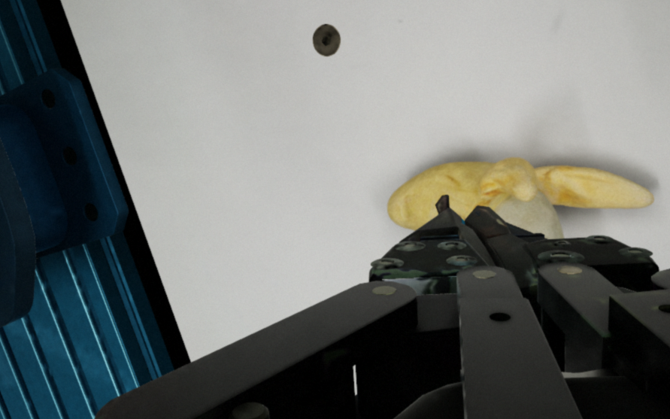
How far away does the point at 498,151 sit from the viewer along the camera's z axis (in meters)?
0.37

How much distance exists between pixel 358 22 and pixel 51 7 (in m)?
0.34

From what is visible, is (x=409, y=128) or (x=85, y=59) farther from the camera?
(x=85, y=59)

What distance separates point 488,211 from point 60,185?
43.2cm

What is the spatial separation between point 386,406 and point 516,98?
282 mm

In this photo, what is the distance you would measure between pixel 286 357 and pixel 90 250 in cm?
50.5

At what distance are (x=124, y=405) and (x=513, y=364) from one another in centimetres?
4.8

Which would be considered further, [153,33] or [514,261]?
[153,33]

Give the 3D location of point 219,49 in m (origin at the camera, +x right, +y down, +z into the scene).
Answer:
(-0.079, -0.110, 0.439)

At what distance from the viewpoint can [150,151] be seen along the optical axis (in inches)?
19.26

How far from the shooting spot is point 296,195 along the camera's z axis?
0.44 metres

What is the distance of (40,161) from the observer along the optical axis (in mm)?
517

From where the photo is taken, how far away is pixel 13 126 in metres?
0.50

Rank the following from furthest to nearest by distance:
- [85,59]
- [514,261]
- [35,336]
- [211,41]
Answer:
1. [35,336]
2. [85,59]
3. [211,41]
4. [514,261]

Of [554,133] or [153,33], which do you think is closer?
[554,133]

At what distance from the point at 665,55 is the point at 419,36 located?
13.1 cm

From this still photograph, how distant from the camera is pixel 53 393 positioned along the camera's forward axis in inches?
24.39

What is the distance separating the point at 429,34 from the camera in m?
0.37

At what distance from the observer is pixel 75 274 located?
565 mm

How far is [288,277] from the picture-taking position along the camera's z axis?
461 millimetres

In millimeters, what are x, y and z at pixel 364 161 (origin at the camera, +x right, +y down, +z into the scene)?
(19, -31, 411)

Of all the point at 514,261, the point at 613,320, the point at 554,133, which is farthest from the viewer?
the point at 554,133

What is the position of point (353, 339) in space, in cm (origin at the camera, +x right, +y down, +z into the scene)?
(0.3, 2.0, 9.7)
